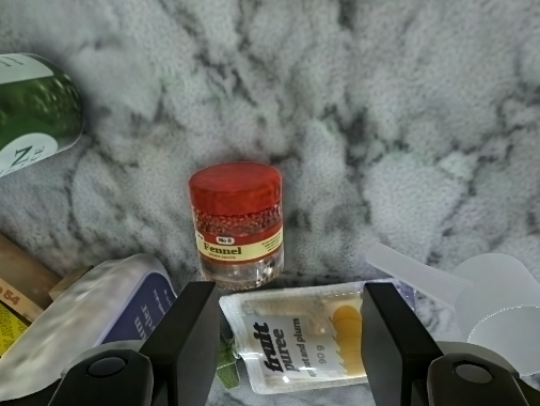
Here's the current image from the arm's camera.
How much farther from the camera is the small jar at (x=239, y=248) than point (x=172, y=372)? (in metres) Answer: From the camera, the small jar at (x=239, y=248) is more distant than point (x=172, y=372) by 0.119 metres.
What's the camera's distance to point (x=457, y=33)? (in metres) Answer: Measured from the camera, point (x=457, y=33) is 0.172 metres away.
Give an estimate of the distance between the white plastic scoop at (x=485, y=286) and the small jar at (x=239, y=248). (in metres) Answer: The small jar at (x=239, y=248) lies at a distance from the white plastic scoop at (x=485, y=286) of about 0.118 metres.
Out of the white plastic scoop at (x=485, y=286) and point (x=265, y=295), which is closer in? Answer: Comparing the white plastic scoop at (x=485, y=286) with point (x=265, y=295), the nearer to the camera is the white plastic scoop at (x=485, y=286).
